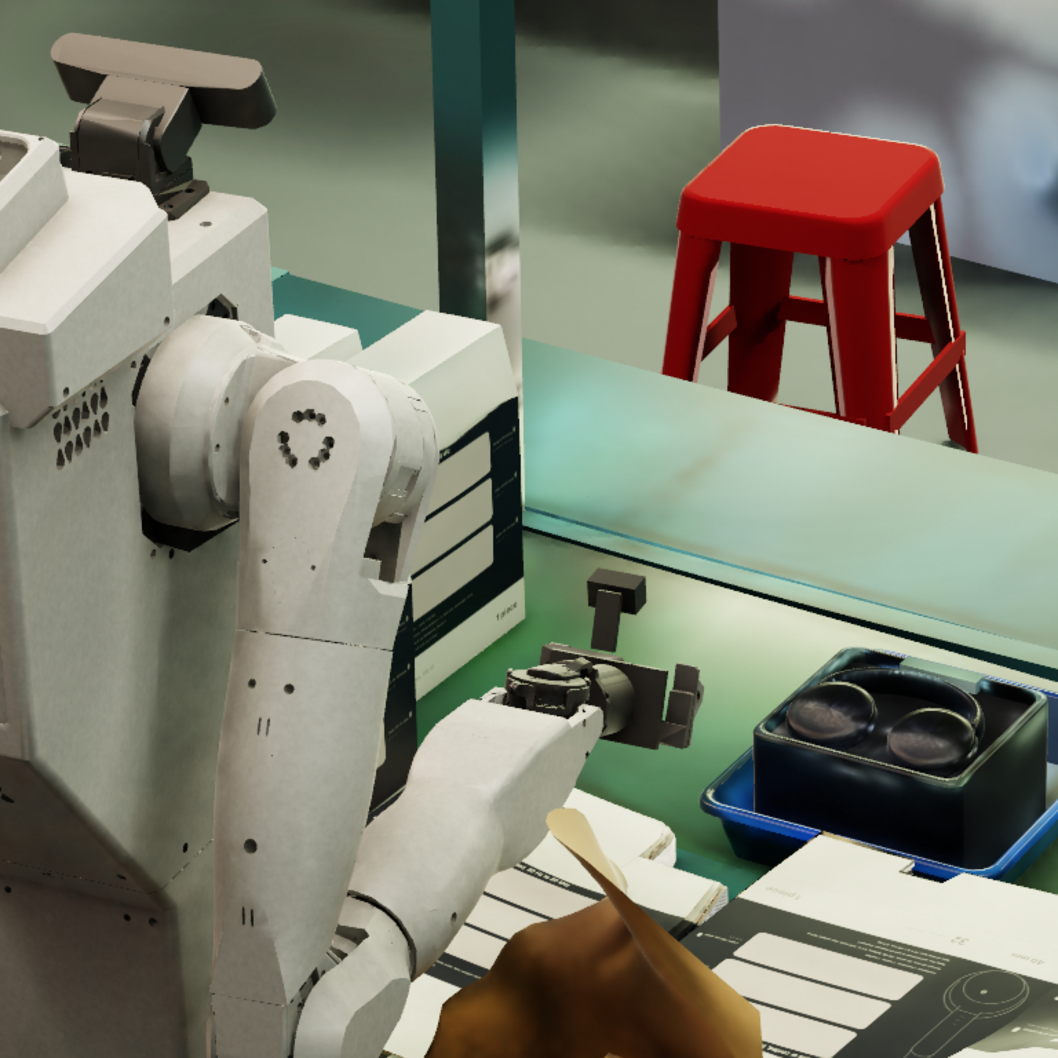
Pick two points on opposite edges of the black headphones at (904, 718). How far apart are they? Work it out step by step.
True span ≈ 16.7 cm
Opposite edges: (801, 691), (981, 739)
Span in pixels = sqrt((981 - 801)^2 + (739 - 691)^2) = 186 px
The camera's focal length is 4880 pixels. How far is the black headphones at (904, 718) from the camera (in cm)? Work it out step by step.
Distance = focal length * true span / span in pixels = 4880 * 16.7 / 186 = 438.2 cm
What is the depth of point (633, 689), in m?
3.94
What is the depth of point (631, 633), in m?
4.62
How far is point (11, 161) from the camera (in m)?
3.40
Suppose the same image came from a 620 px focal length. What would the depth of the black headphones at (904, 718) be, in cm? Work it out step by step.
Distance = focal length * true span / span in pixels = 620 * 16.7 / 186 = 55.7 cm
